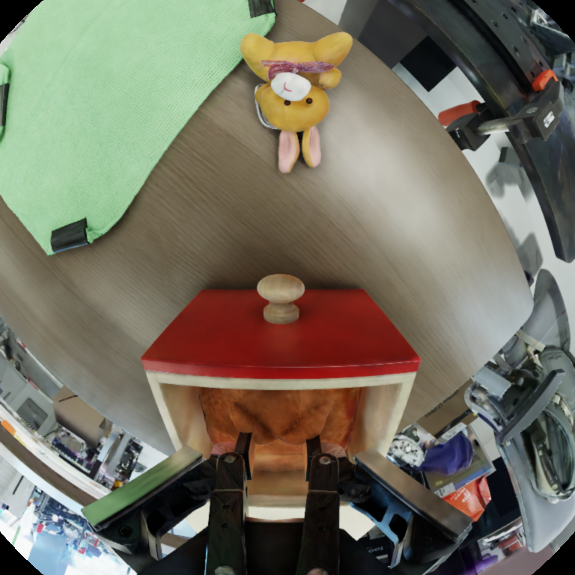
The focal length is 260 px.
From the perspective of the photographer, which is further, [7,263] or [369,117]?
[7,263]

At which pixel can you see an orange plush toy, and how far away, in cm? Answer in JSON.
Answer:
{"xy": [293, 103], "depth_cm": 11.0}

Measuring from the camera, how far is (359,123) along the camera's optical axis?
135 mm

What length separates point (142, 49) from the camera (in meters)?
0.105

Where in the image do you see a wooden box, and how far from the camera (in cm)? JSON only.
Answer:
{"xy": [223, 326], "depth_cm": 12.2}

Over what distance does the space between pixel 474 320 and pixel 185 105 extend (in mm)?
279

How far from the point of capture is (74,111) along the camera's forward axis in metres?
0.117

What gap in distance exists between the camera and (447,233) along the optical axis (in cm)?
16.1

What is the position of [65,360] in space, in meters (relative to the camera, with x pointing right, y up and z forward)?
(-0.252, -0.083, 0.211)

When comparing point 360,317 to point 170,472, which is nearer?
point 170,472

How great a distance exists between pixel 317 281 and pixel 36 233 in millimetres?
252

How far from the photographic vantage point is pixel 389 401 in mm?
107

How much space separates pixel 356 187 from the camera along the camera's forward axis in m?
0.151

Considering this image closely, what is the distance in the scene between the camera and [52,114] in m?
0.115

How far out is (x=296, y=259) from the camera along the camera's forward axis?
0.555 feet

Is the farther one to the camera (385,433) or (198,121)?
(198,121)

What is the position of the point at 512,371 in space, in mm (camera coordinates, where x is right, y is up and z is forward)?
(618, -231, 499)

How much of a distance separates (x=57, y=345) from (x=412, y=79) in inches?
45.18

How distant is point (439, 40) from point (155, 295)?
0.296 meters
